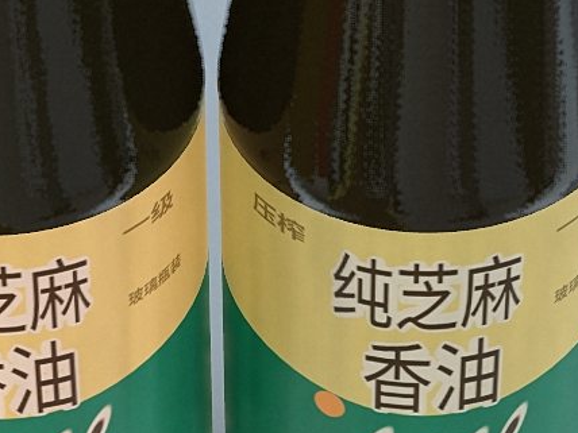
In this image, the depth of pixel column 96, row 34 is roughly 53 centimetres.
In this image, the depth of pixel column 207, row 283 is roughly 59 centimetres.
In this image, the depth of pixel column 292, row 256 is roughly 56 centimetres.
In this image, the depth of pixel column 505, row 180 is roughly 54 centimetres.
